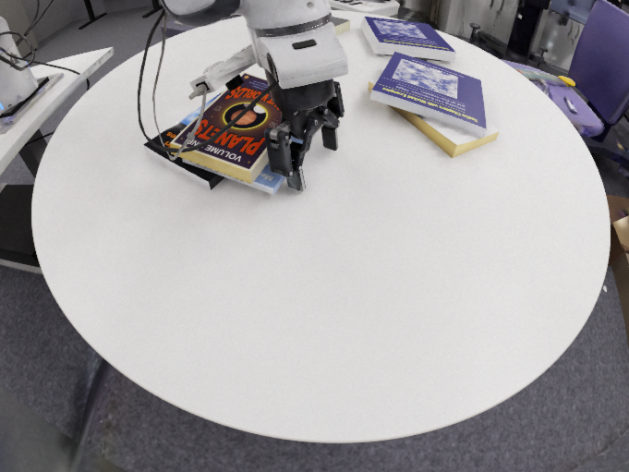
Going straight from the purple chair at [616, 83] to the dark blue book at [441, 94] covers 119.7 centimetres.
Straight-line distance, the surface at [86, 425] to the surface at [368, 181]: 114.5 centimetres.
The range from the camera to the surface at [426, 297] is 34.2 centimetres.
